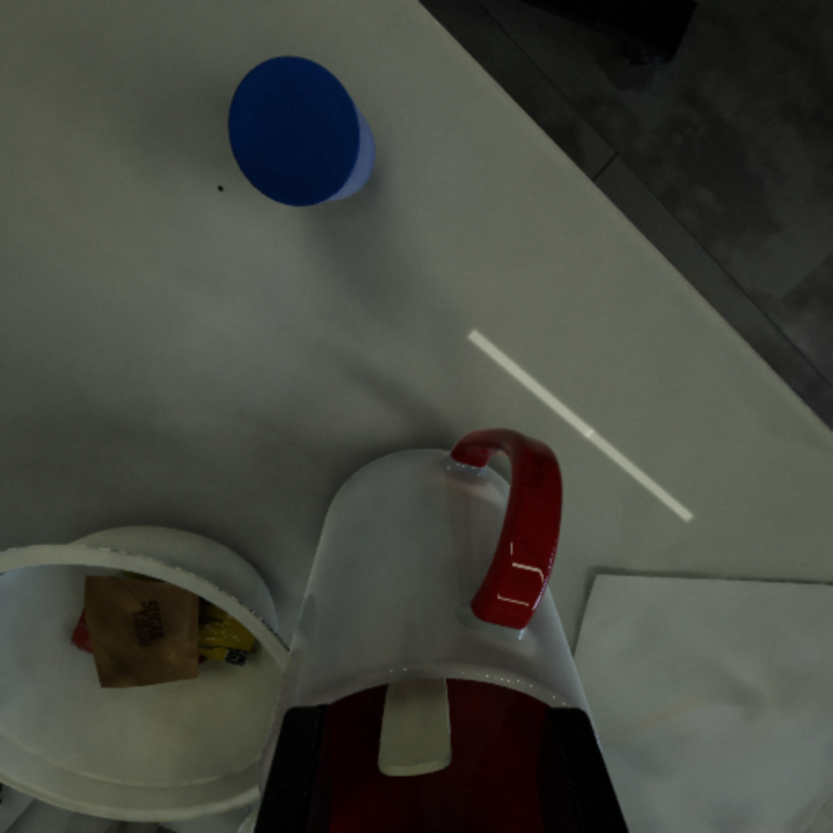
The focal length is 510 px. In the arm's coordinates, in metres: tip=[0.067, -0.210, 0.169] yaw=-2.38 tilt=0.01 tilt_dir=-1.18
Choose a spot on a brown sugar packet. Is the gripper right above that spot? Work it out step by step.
Brown sugar packet: pixel (157, 643)
Where the gripper would land: (424, 426)
Gap right in the image ≈ -0.117 m
Gap up in the image ≈ -0.093 m
Image right, in the arm's axes = (cos(yaw), sin(yaw)) = (cos(-2.38), sin(-2.38)) = (-0.724, -0.690)
Image up, in the arm's axes = (-sin(yaw), cos(yaw)) = (0.690, -0.724)
Move = gap right × image right + gap up × image up = -0.117 × (-0.724, -0.690) + (-0.093) × (0.690, -0.724) = (0.021, 0.148) m
New position = tip + move = (0.067, -0.210) + (0.021, 0.148) = (0.088, -0.062) m
Length of the move = √(0.021² + 0.148²) = 0.149 m
Lined up (within 0.02 m)? 0.149 ≥ 0.02, so no
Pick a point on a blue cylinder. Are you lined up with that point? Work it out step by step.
Blue cylinder: pixel (322, 158)
Where the gripper would land: (424, 426)
Gap right in the image ≈ -0.025 m
Gap up in the image ≈ 0.097 m
Image right, in the arm's axes = (cos(yaw), sin(yaw)) = (cos(-2.38), sin(-2.38)) = (-0.724, -0.690)
Image up, in the arm's axes = (-sin(yaw), cos(yaw)) = (0.690, -0.724)
Move = gap right × image right + gap up × image up = -0.025 × (-0.724, -0.690) + 0.097 × (0.690, -0.724) = (0.085, -0.053) m
New position = tip + move = (0.067, -0.210) + (0.085, -0.053) = (0.152, -0.263) m
Length of the move = √(0.085² + (-0.053)²) = 0.100 m
Lined up (within 0.02 m)? 0.100 ≥ 0.02, so no
